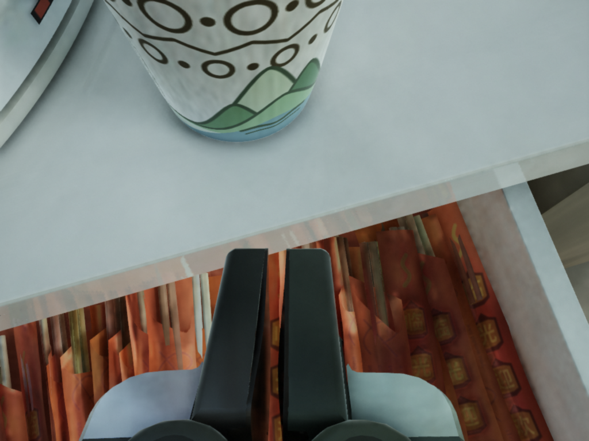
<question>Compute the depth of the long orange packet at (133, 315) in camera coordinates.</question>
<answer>0.314 m</answer>
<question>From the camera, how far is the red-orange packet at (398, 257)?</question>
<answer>0.334 m</answer>
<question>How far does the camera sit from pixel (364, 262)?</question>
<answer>0.330 m</answer>
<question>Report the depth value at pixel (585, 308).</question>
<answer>1.069 m</answer>
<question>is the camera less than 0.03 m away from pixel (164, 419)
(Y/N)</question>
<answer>N</answer>
